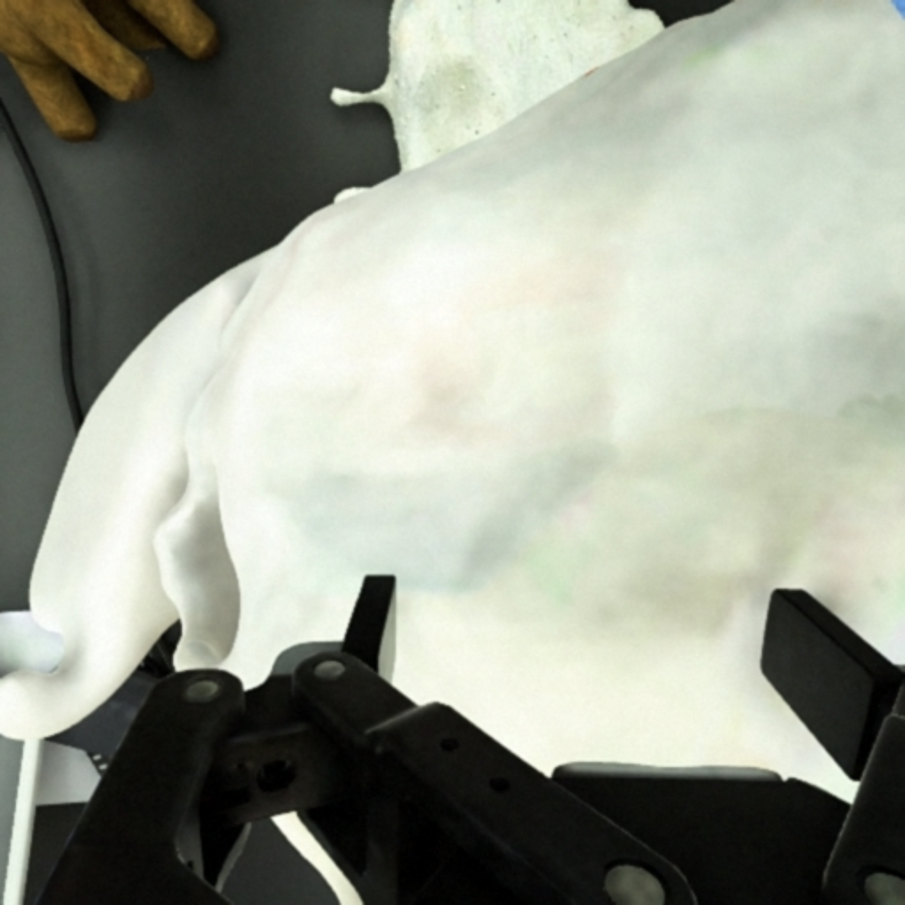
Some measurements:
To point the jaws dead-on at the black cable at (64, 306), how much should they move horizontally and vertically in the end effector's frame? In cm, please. The planar move that aligns the end effector with the black cable at (64, 306) is 29.1 cm to the left and 6.3 cm up.
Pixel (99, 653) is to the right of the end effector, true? no
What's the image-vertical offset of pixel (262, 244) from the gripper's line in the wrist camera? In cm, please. In tool coordinates, the vertical delta from the gripper's pointing axis to pixel (262, 244) is 10.5 cm up.
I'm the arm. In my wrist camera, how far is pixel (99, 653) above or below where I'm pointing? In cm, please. From the hand camera's perspective, pixel (99, 653) is offset from the gripper centerline by 11.1 cm down.
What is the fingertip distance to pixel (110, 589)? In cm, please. Pixel (110, 589) sits 26.8 cm from the gripper's fingertips.
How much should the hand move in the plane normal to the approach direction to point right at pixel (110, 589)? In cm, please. To center pixel (110, 589) on the tool axis, the gripper moves 20.3 cm to the left and 7.3 cm down.
